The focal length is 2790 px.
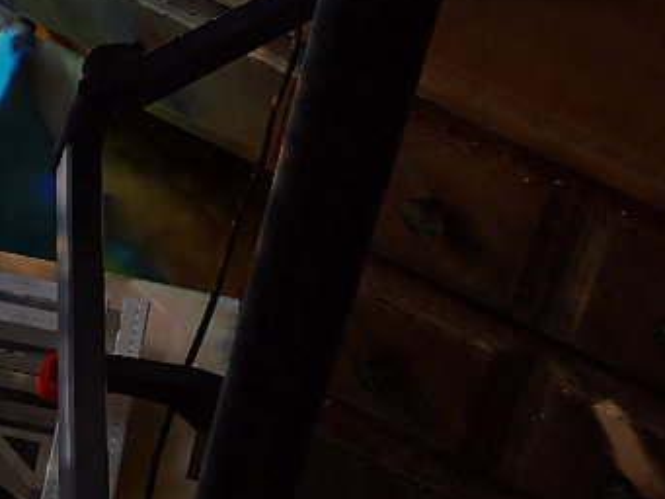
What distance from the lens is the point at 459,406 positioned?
193.9 cm

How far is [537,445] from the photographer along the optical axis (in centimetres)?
192.8

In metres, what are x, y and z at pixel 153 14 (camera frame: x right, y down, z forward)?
(-0.117, -0.153, 1.826)

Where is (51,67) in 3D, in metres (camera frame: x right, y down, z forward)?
(-0.168, -0.109, 1.672)

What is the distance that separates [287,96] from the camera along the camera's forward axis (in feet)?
5.963

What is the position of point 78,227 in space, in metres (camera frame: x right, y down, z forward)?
(-0.122, -0.011, 1.341)

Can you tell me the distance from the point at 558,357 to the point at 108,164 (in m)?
0.348

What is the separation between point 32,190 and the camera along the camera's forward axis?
1.755 metres

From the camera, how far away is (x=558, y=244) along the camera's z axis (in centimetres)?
181.0

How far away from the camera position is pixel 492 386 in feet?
6.288

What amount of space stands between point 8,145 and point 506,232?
33.1 cm

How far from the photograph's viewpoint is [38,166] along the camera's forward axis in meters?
1.743

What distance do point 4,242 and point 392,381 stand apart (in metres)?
0.297

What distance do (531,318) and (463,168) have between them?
127 millimetres

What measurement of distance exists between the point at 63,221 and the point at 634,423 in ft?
2.064

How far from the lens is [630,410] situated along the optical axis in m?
1.872

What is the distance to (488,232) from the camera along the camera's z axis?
182.2cm
